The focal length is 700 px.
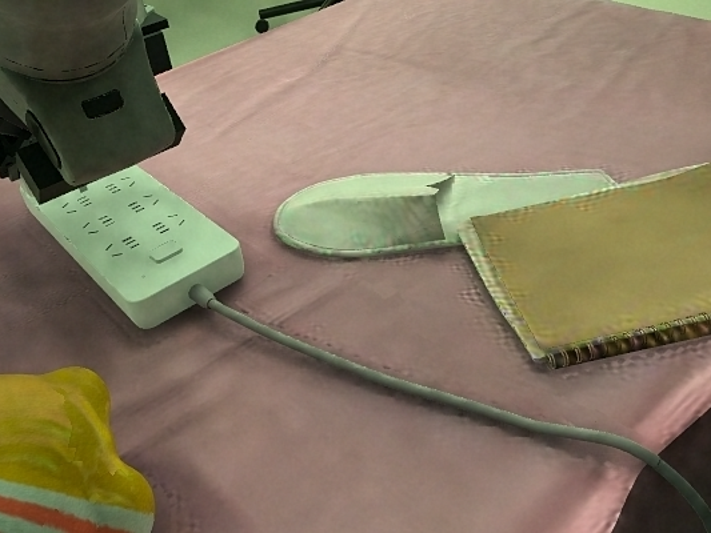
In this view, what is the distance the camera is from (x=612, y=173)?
58.4 centimetres

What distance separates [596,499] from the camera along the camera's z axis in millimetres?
354

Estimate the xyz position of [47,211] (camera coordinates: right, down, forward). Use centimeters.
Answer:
(-25.2, -4.5, 56.9)

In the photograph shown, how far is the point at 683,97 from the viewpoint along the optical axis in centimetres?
67.4

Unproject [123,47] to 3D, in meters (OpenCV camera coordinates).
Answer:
(-0.121, -0.114, 0.363)

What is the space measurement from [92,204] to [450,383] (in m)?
0.33

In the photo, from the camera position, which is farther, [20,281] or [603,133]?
[603,133]

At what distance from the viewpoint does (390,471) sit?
380mm

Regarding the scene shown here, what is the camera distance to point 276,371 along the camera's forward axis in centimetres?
44.5

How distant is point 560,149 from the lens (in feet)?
2.04

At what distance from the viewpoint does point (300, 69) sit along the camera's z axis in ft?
2.68

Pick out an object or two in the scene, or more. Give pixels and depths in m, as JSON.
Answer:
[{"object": "power strip cable", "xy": [226, 312], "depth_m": 0.471}, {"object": "white power strip", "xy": [127, 232], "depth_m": 0.533}, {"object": "brown notebook", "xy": [691, 275], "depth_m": 0.464}]

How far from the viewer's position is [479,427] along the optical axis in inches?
15.63

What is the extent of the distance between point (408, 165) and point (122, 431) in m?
0.34

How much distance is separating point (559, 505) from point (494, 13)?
0.70 m

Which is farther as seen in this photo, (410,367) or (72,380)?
(410,367)

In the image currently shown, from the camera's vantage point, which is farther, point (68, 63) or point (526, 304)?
point (526, 304)

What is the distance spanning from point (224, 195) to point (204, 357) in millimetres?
200
